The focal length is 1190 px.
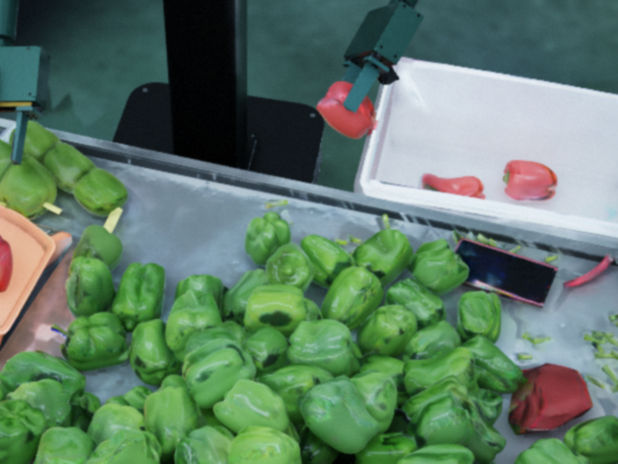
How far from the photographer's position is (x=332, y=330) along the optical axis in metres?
1.767

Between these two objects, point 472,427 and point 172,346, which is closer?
point 472,427

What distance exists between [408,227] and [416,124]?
1.329ft

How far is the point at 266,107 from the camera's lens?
2794 mm

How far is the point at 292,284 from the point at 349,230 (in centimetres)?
23.1

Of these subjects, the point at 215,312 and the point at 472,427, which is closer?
the point at 472,427

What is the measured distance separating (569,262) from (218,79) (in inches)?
31.51

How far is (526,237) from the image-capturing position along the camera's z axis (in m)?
2.036

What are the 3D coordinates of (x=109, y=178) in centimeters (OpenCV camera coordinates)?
(-33.7, -9.1, 201.6)

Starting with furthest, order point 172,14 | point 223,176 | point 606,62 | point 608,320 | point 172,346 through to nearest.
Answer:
point 606,62 > point 172,14 > point 223,176 > point 608,320 > point 172,346

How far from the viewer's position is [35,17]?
3.500 meters

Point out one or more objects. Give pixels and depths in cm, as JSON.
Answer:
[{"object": "green peppers", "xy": [57, 158], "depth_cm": 203.2}, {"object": "red bell pepper", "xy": [340, 121], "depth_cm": 184.2}, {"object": "black phone", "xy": [499, 276], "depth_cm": 197.7}, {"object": "green pepper", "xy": [91, 275], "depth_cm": 183.7}]

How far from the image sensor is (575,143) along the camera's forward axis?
2.349 meters

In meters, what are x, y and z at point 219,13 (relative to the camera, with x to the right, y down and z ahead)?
(-0.168, -0.411, 2.242)

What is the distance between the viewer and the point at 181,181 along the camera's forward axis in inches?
82.72

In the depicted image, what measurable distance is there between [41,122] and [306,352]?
1714mm

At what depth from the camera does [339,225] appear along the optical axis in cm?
205.5

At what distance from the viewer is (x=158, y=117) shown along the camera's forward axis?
9.051 ft
